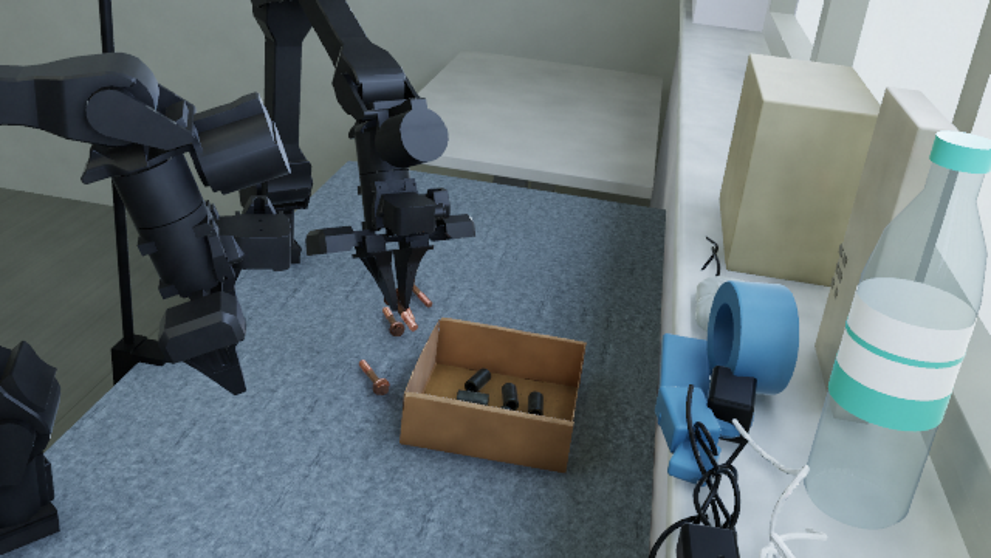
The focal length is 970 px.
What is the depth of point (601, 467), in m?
1.05
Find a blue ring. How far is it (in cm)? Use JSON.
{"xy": [754, 332], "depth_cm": 64.7}
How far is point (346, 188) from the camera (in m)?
1.72
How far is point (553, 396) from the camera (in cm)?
116.2
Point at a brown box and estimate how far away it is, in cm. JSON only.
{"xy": [440, 417], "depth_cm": 102.2}
